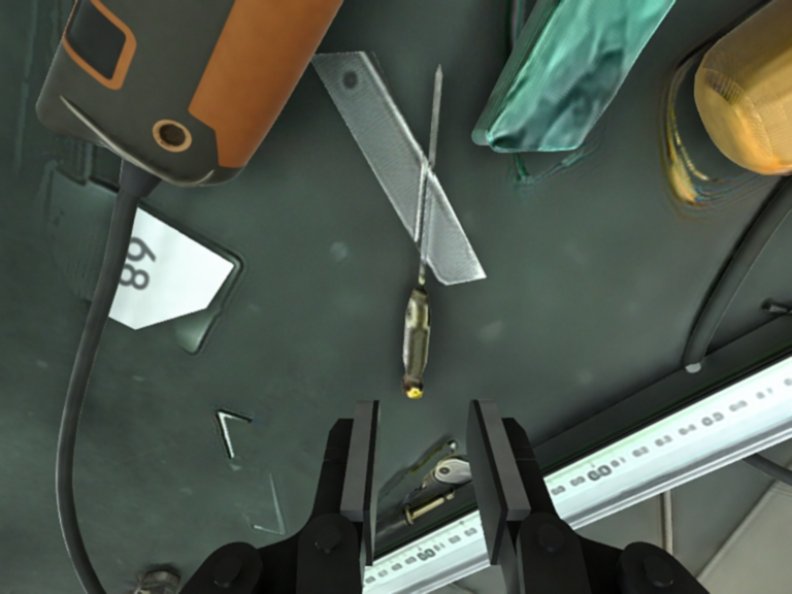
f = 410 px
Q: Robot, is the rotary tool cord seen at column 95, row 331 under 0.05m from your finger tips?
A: no
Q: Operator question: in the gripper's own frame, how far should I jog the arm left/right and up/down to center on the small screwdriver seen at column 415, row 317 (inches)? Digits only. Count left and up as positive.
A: (0.1, 0.5)
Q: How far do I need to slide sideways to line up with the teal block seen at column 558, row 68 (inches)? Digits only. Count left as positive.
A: -1.2
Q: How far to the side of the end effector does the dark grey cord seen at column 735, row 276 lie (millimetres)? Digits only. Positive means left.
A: -117
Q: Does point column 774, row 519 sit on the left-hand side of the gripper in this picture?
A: no
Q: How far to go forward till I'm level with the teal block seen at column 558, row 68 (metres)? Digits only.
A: 0.024
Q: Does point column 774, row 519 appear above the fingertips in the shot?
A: no
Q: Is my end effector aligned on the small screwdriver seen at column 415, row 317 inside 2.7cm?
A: yes
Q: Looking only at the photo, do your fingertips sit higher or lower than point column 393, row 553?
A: higher
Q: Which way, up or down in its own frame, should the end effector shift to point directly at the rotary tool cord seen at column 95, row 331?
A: up
